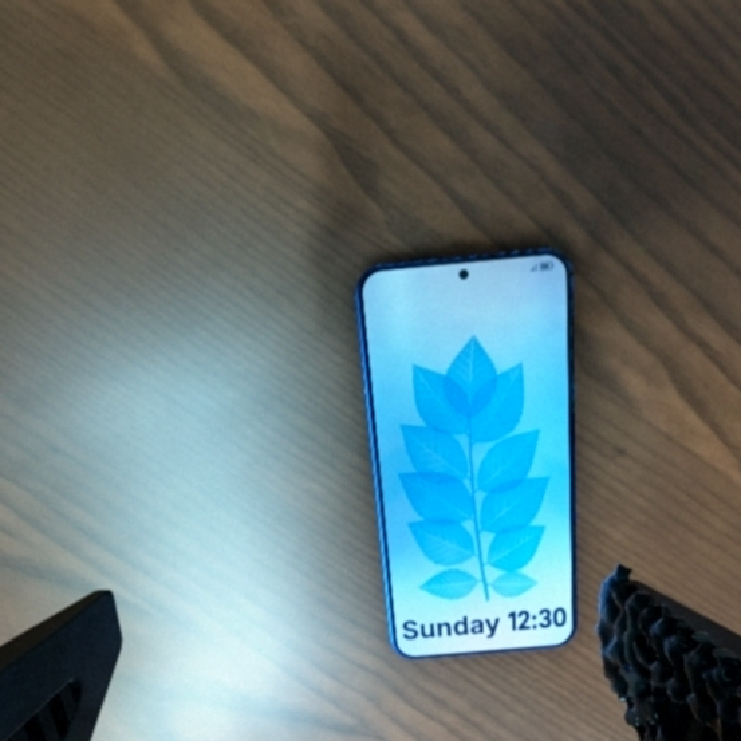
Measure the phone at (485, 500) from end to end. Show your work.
True size ≈ 15.7 cm
Opposite edges: (461, 257), (500, 652)
Size in pixels = √((500 − 461)² + (652 − 257)²) = 397 px
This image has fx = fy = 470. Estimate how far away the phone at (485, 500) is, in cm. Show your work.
Distance from the camera = focal length × true size ÷ size in pixels = 470 × 15.7 ÷ 397 = 18.6 cm
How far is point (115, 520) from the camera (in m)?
0.187
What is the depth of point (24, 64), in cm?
15.5
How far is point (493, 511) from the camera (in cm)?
18.1
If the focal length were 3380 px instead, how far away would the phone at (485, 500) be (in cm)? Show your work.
Distance from the camera = focal length × true size ÷ size in pixels = 3380 × 15.7 ÷ 397 = 133.7 cm
